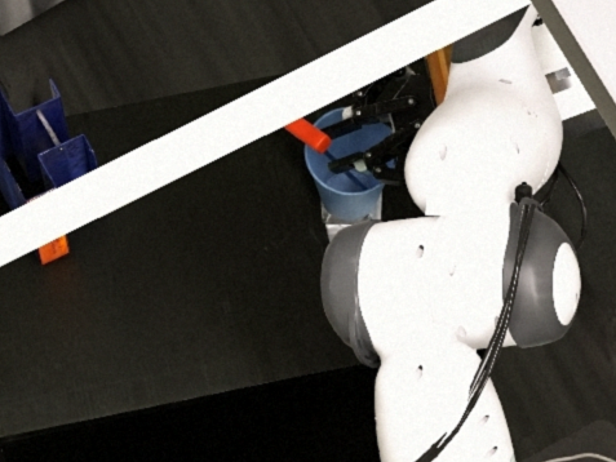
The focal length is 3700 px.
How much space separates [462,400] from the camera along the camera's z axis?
3008mm

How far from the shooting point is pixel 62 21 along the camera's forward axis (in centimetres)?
482.4

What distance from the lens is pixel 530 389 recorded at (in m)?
4.661

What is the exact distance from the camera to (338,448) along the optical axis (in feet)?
12.899

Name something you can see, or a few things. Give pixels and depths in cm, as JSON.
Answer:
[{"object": "blue rack", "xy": [44, 140], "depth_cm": 362.8}]

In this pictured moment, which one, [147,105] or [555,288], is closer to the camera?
[555,288]

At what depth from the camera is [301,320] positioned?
367.2 cm

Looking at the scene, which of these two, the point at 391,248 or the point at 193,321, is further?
the point at 193,321

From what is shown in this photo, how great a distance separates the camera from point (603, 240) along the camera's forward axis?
15.503ft

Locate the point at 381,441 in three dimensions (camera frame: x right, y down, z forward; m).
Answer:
(0.061, 0.174, 3.050)

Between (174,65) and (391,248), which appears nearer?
(391,248)

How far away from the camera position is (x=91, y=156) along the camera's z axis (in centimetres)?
356.4

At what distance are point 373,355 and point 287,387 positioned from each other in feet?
1.926

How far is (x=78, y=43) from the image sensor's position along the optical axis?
189.54 inches

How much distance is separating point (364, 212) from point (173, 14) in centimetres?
120.6

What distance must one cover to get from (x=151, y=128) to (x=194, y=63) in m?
1.073

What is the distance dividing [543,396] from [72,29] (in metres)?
0.783

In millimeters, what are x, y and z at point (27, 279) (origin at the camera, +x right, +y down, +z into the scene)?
(-280, 48, 3686)
